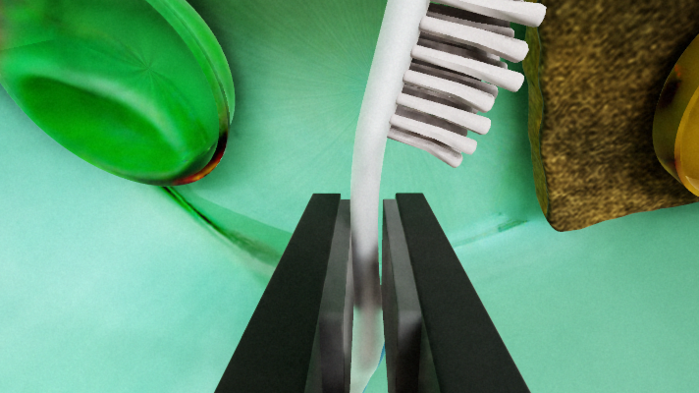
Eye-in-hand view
The gripper is lined up with the green disc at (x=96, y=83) once it moves 0.13 meters left and 0.03 meters up.
The z-distance from the camera to the green disc is 0.15 meters.
